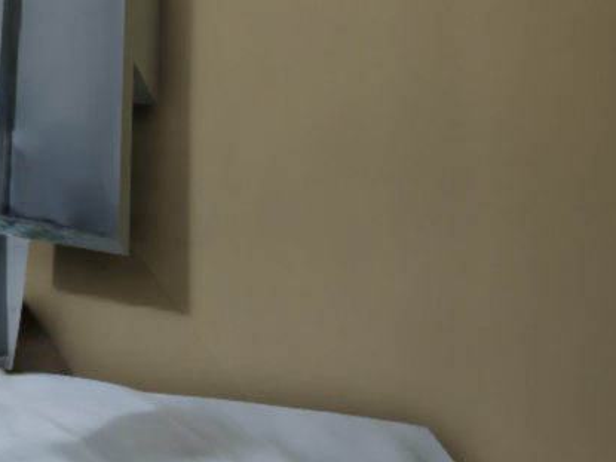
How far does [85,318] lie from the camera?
1.171ft

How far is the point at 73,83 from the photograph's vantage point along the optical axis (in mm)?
363

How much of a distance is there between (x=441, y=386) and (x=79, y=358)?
8.7 centimetres

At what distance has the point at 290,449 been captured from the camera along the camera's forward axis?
0.315m

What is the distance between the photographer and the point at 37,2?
0.377 meters

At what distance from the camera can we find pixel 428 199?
0.354 meters

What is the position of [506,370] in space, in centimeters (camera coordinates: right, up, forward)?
(4.4, -3.1, 33.0)

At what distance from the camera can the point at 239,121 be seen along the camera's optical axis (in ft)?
1.230

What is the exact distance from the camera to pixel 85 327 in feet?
1.167

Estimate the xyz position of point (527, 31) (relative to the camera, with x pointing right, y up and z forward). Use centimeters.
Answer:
(5.4, 4.9, 37.0)

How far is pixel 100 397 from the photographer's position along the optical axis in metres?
0.330

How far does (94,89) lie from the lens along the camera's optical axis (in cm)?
36.1

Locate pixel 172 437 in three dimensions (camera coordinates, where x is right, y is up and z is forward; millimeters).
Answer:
(-29, -44, 312)

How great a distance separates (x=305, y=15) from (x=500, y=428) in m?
0.125
